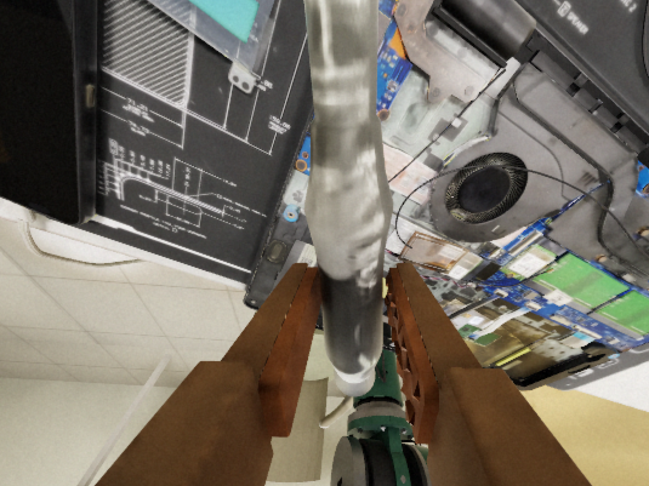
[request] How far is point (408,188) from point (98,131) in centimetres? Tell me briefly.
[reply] The segment joining point (408,188) and point (98,131) has a length of 17.7 centimeters.
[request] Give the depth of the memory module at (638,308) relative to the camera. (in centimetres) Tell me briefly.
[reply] In this image, the depth of the memory module at (638,308) is roughly 15.3 centimeters.
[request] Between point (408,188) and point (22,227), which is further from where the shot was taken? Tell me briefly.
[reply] Out of point (22,227) and point (408,188), the one further from the camera is point (22,227).
